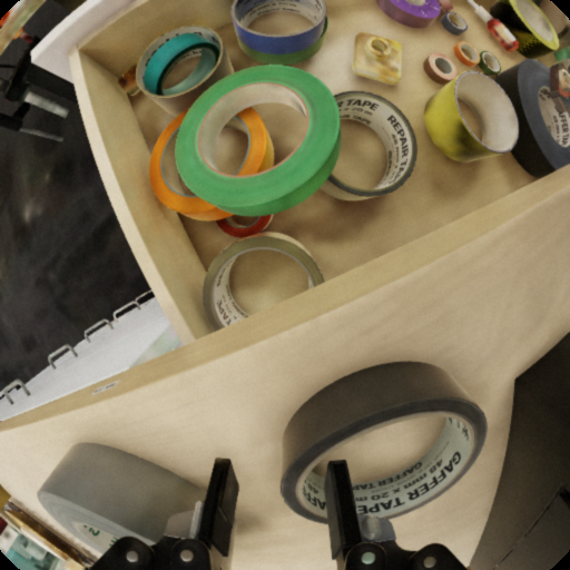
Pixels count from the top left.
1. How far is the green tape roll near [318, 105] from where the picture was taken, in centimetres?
14.3
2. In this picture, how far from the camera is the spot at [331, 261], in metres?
0.250
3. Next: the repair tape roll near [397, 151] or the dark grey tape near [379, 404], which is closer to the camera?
dark grey tape
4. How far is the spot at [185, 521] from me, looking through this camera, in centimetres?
6.2
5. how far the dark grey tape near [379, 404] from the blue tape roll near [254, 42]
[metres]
0.264
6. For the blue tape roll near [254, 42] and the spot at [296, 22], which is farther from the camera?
spot at [296, 22]
